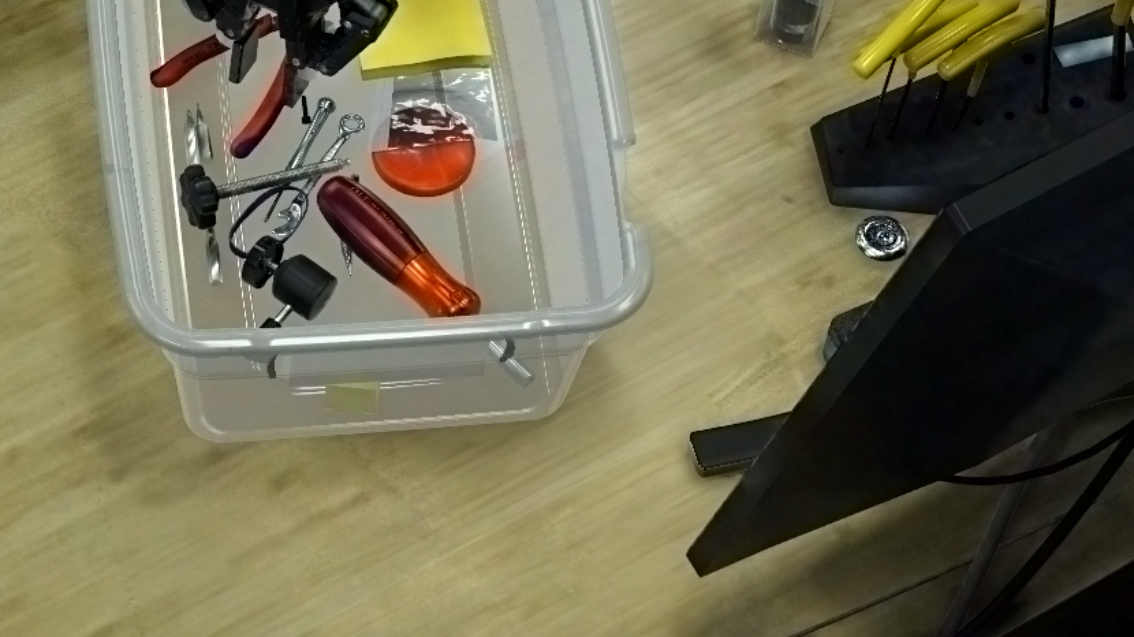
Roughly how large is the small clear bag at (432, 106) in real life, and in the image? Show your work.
True size ≈ 7.1 cm
Edge pixels: (371, 113), (493, 101)
Size in pixels = √((493 − 371)² + (113 − 101)²) = 123 px
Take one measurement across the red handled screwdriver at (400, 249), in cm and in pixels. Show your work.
True size ≈ 3.0 cm
Edge pixels: (377, 273), (415, 235)
Size in pixels = √((415 − 377)² + (273 − 235)²) = 54 px
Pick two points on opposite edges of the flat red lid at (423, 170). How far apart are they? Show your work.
True size ≈ 5.3 cm
Edge pixels: (380, 176), (472, 165)
Size in pixels = √((472 − 380)² + (176 − 165)²) = 93 px
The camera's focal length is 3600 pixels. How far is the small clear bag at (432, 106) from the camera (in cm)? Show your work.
Depth = focal length × true size / size in pixels = 3600 × 7.1 / 123 = 207.8 cm
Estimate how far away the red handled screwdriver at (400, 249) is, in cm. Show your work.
Depth = focal length × true size / size in pixels = 3600 × 3.0 / 54 = 200.0 cm
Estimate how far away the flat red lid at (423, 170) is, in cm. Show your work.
Depth = focal length × true size / size in pixels = 3600 × 5.3 / 93 = 205.2 cm
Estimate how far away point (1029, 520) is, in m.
1.924
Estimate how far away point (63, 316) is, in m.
1.965
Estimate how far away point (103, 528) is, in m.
1.886
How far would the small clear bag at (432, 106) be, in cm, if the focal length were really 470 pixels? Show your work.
Depth = focal length × true size / size in pixels = 470 × 7.1 / 123 = 27.1 cm
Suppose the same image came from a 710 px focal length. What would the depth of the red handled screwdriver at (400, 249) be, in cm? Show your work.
Depth = focal length × true size / size in pixels = 710 × 3.0 / 54 = 39.4 cm
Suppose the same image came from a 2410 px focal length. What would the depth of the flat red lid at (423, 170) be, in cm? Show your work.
Depth = focal length × true size / size in pixels = 2410 × 5.3 / 93 = 137.3 cm
